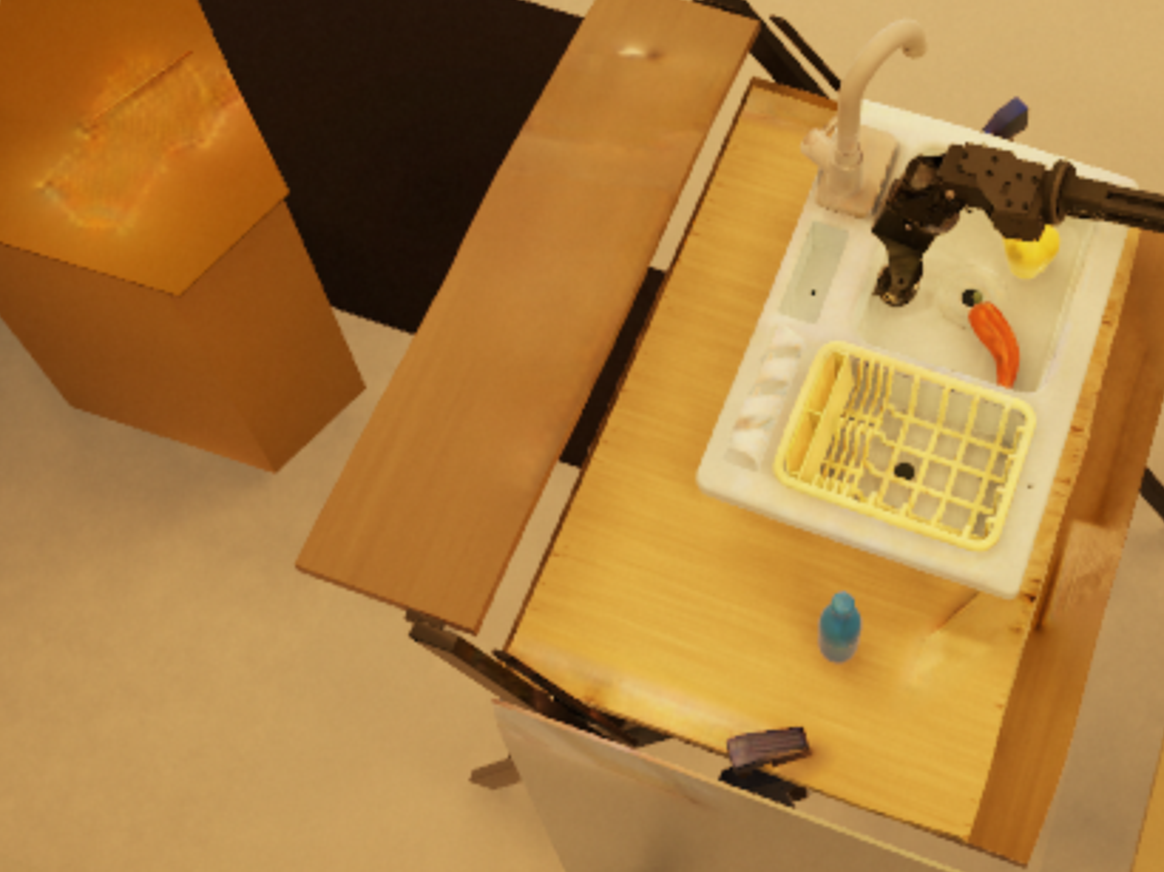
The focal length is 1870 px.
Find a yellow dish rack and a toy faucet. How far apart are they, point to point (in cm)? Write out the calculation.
Yellow dish rack: at (836, 384), depth: about 149.4 cm
Toy faucet: at (841, 180), depth: about 155.5 cm
Offset in the image plane: about 16.5 cm
Depth offset = 155.5 - 149.4 = 6.1 cm
Straight-line distance = sqrt(offset in the image plane^2 + depth offset^2) = sqrt(16.5^2 + 6.1^2) = 17.6 cm
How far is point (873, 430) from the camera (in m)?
1.490
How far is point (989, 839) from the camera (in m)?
1.414
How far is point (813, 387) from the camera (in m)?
1.493
